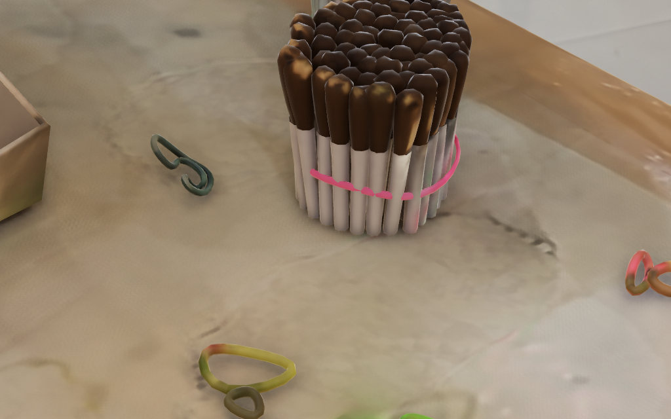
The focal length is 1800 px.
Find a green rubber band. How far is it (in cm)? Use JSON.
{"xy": [186, 182], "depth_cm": 56.5}
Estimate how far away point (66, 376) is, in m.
0.51
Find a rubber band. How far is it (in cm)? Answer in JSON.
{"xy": [660, 287], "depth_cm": 54.0}
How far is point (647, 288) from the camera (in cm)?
54.1
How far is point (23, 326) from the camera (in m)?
0.52
